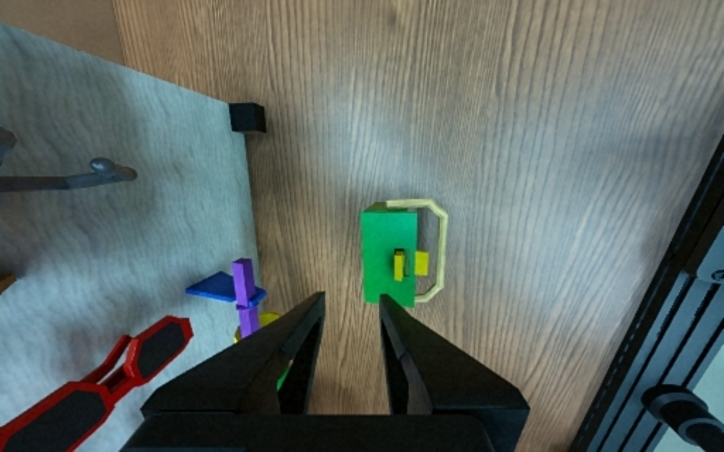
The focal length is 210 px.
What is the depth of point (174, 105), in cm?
22.4
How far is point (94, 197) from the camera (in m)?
0.173
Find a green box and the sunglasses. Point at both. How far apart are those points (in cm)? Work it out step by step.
Green box: pixel (399, 232), depth ≈ 21.7 cm
Sunglasses: pixel (65, 432), depth ≈ 12.6 cm
Offset in the image plane ≈ 24.7 cm
Depth offset = 21.7 − 12.6 = 9.1 cm
Straight-line distance = √(offset in the image plane² + depth offset²) = √(24.7² + 9.1²) = 26.3 cm
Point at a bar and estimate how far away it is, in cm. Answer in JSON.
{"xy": [243, 278], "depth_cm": 22.6}
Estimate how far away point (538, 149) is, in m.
0.232
